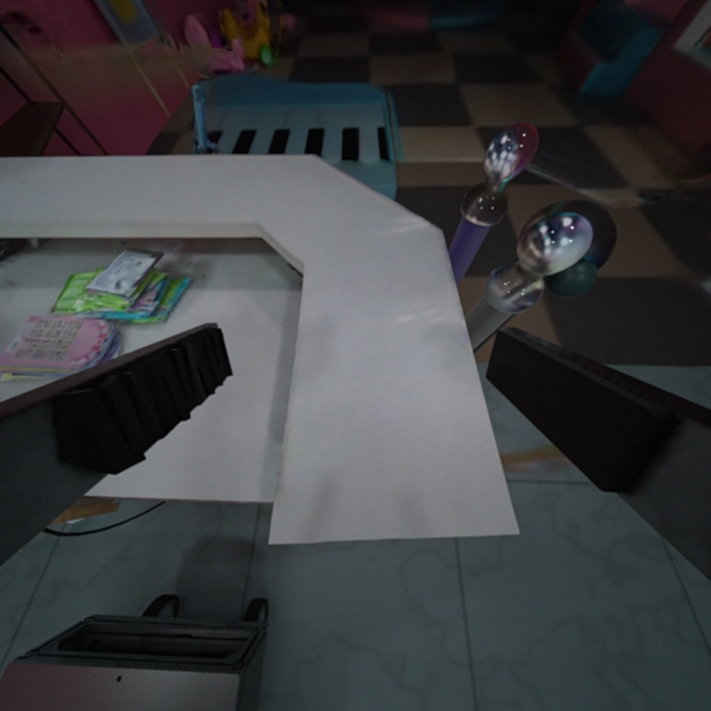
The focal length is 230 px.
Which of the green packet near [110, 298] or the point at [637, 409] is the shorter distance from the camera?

point at [637, 409]

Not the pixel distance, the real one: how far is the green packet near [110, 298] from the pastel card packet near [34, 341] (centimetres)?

17.1

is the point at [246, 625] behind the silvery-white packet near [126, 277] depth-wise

Yes

